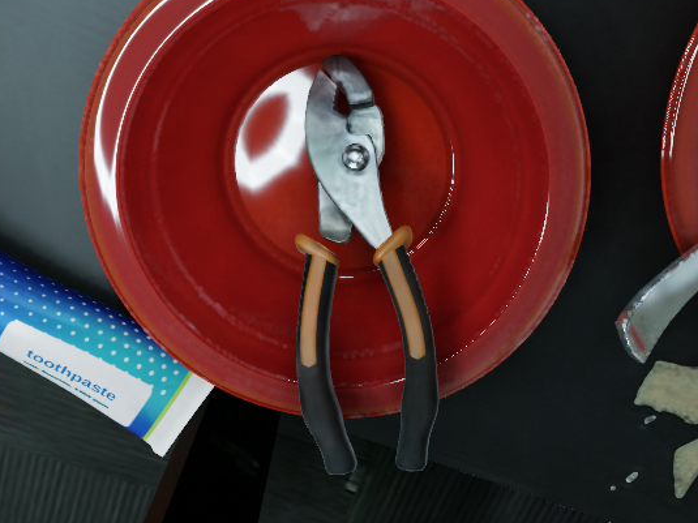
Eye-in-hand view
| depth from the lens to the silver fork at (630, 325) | 25.0 centimetres |
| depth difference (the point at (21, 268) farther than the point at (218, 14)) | 6.7 centimetres |
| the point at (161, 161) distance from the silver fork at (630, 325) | 17.3 centimetres |
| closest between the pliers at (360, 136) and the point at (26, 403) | The pliers at (360, 136) |
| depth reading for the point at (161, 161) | 28.6 centimetres |
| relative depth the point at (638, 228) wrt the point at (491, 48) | 6.8 centimetres |
